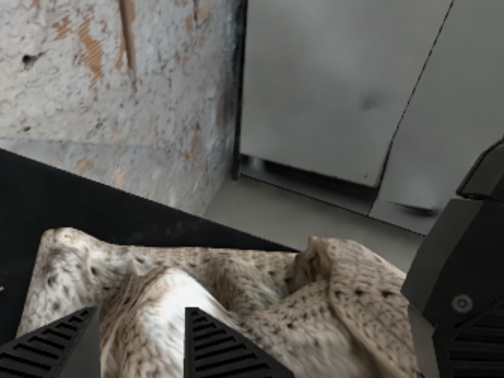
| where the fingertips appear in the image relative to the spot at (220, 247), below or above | Below. |
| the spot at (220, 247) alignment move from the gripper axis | 3.8 centimeters to the right / 2.7 centimeters down. |
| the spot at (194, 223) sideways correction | 1.6 centimeters to the right. |
